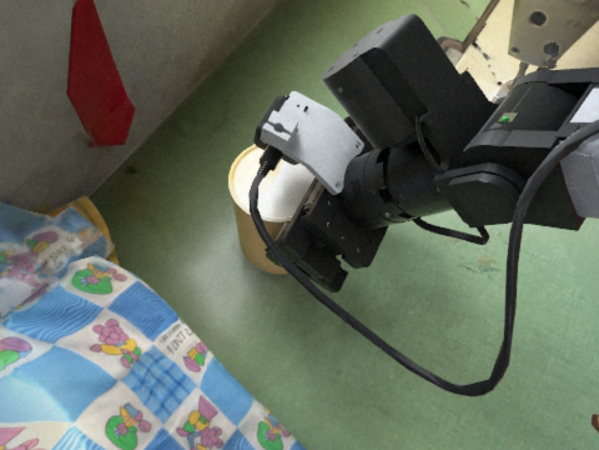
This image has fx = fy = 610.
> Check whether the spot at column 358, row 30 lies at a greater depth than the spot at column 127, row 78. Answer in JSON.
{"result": true}
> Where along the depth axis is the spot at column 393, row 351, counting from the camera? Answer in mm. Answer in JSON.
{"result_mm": 398}
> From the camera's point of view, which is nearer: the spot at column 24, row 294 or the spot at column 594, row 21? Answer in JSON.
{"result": "spot at column 24, row 294"}
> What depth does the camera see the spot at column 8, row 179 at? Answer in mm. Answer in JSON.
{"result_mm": 504}
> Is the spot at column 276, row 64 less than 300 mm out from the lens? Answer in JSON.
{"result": false}
